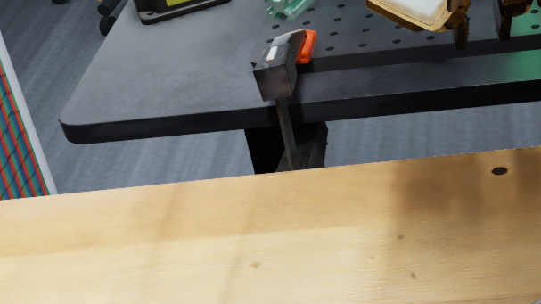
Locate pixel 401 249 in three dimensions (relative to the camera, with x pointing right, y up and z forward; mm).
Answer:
(72, -53, 635)

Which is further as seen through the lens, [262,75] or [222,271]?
[262,75]

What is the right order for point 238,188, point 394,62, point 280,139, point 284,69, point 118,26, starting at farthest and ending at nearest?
1. point 280,139
2. point 118,26
3. point 394,62
4. point 284,69
5. point 238,188

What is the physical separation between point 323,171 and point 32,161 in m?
1.350

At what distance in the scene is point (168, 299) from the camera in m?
0.640

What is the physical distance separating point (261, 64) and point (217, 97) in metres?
0.078

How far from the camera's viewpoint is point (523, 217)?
637 mm

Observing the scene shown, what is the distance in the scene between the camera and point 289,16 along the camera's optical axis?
930 mm

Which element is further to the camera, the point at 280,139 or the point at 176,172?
the point at 176,172

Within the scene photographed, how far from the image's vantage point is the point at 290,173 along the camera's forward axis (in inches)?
28.60

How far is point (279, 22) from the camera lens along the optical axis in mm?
934

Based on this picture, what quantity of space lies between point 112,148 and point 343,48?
1.817 meters

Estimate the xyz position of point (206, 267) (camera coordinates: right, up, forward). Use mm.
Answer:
(-36, -65, 658)

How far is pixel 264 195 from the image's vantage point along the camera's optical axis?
71.1 centimetres

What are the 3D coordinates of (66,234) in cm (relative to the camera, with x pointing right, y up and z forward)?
(-12.6, -5.1, 71.8)

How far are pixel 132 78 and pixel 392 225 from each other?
1.125 ft

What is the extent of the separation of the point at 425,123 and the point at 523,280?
1.875m

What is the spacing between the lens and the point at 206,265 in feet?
2.165

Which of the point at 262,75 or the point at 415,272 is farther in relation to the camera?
the point at 262,75

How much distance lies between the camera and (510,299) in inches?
22.86

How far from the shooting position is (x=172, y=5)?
1.013 metres

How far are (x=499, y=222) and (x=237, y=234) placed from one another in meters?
0.152

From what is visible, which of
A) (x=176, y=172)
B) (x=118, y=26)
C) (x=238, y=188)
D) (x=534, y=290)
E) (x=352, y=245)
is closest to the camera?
(x=534, y=290)
